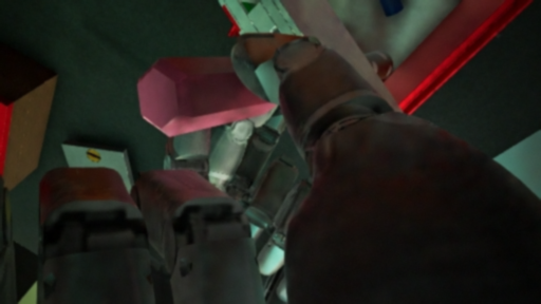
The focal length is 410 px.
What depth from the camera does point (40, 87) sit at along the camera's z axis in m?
0.405

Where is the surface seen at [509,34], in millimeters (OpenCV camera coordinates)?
(181, -89, 312)

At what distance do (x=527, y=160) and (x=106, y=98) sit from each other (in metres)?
0.447

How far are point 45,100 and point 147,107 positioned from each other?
14.70 inches

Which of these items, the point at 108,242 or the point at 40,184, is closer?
the point at 108,242

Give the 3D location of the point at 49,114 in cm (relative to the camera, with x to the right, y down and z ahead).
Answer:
(-24.6, -4.2, 46.0)

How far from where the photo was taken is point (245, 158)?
281 mm

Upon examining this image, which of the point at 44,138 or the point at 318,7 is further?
the point at 44,138

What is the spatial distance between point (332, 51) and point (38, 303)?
0.292 ft

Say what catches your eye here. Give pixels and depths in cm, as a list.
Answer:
- box (30,111): 41.3 cm

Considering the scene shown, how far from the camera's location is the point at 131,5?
14.41 inches

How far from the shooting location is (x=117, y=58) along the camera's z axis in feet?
1.312

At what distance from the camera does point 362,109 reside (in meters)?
0.088

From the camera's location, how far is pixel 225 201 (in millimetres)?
78

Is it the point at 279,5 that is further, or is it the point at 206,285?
the point at 279,5

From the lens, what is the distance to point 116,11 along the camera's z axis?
14.65 inches

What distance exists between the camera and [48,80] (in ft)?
1.353

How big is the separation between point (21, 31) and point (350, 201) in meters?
0.448
